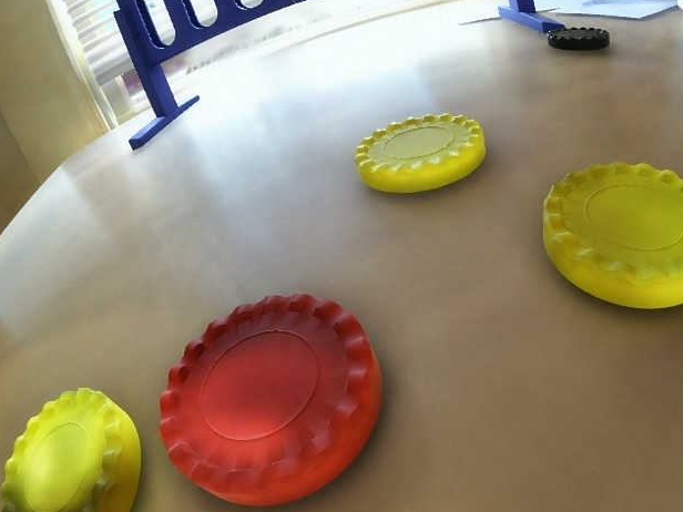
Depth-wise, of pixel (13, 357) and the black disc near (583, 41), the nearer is pixel (13, 357).
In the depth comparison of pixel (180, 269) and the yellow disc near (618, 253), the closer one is the yellow disc near (618, 253).
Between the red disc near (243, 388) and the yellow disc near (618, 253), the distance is 5cm.
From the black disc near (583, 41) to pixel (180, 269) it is 18cm.
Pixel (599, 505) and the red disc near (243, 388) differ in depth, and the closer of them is pixel (599, 505).
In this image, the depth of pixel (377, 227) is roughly 8cm.
